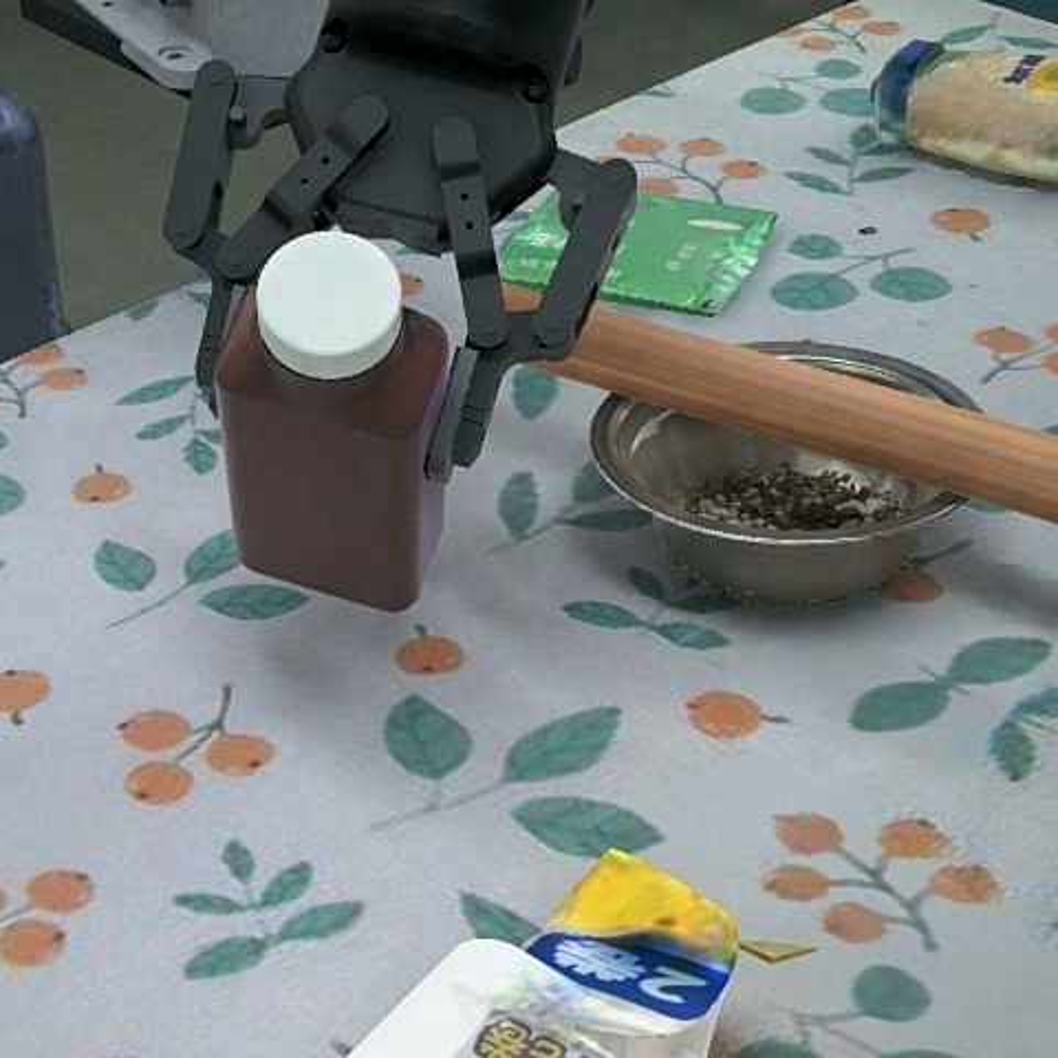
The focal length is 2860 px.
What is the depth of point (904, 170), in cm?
123.4
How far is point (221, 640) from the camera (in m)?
0.947
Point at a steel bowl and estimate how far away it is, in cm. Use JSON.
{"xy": [660, 439], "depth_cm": 98.9}
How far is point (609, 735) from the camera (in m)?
0.889
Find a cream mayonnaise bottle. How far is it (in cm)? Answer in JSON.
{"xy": [1010, 137], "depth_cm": 120.0}
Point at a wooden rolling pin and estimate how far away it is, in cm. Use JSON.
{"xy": [770, 408], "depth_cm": 93.6}
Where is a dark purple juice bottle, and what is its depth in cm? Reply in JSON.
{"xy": [371, 428], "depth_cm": 80.4}
